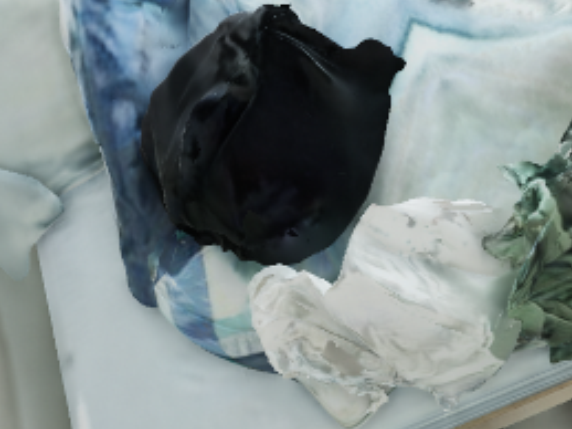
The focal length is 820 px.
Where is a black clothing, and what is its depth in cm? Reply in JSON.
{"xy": [239, 109], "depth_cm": 98.8}
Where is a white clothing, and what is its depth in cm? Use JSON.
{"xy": [398, 284], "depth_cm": 82.3}
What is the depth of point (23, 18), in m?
1.218
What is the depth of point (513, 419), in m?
1.080
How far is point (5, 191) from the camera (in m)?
1.141
